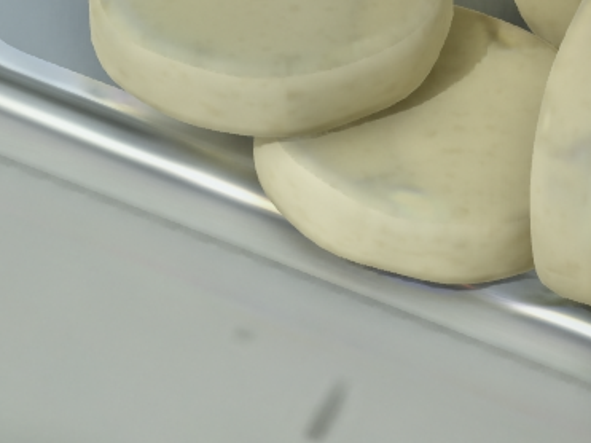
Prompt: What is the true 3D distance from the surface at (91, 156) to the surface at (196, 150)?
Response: roughly 0.6 inches

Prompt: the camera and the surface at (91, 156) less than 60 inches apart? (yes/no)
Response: yes

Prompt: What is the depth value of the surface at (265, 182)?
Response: roughly 25.3 inches

